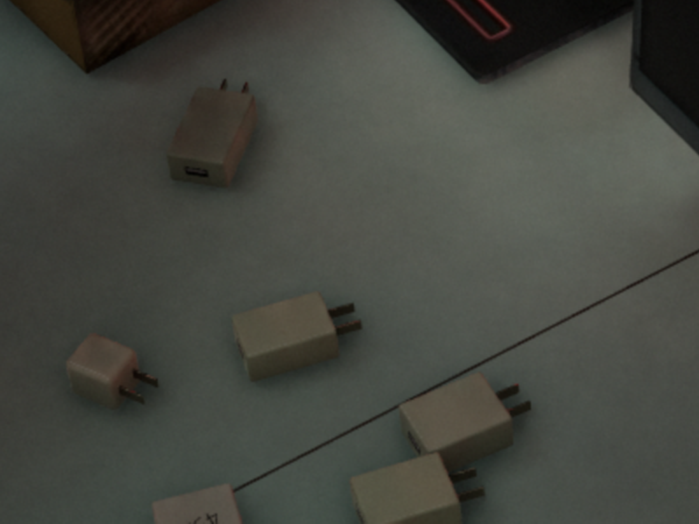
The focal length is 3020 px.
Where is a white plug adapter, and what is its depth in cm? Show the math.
Location: (386, 491)
Endpoints: (350, 488), (483, 488)
Size in pixels = 483 - 350 = 133 px
Real size: about 6.4 cm
Depth = focal length * real size / size in pixels = 3020 * 6.4 / 133 = 145.3 cm
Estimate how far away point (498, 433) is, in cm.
147.7
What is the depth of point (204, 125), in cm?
164.3
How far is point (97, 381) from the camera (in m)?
1.520
